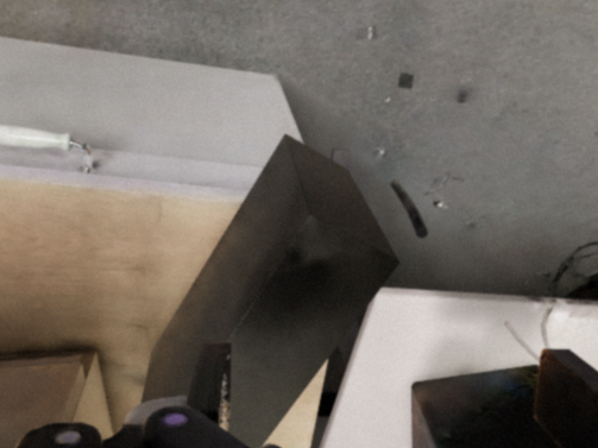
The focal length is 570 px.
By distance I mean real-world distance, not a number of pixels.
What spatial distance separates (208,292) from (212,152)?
0.856 ft

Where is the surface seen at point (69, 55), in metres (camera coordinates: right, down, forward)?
(-0.423, -0.311, 1.048)

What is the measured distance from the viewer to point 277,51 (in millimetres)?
1284

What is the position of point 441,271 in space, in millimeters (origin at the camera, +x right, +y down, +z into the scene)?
(393, 131, 1575)

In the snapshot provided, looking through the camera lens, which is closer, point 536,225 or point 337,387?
point 536,225

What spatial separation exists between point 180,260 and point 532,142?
3.929ft

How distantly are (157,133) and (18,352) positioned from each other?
29.7 cm

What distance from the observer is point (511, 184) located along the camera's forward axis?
1486 millimetres

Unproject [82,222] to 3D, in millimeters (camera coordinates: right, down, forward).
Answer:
(-178, -1, 467)

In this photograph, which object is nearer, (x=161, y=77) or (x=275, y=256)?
(x=275, y=256)

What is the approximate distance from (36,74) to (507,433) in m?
0.854

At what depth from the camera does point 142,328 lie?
0.516m

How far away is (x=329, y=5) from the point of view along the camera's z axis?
4.116 feet

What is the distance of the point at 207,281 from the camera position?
454 millimetres

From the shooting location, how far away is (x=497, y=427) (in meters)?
0.768

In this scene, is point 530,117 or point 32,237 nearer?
point 32,237

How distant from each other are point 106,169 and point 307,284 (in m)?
0.306

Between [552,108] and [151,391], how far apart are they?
128.2 centimetres

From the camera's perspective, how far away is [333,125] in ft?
4.491

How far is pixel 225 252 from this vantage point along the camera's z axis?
0.445 m

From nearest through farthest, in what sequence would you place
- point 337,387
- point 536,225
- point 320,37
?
point 320,37 < point 536,225 < point 337,387

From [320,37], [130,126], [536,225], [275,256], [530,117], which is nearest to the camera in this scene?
[275,256]

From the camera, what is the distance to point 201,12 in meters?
1.232
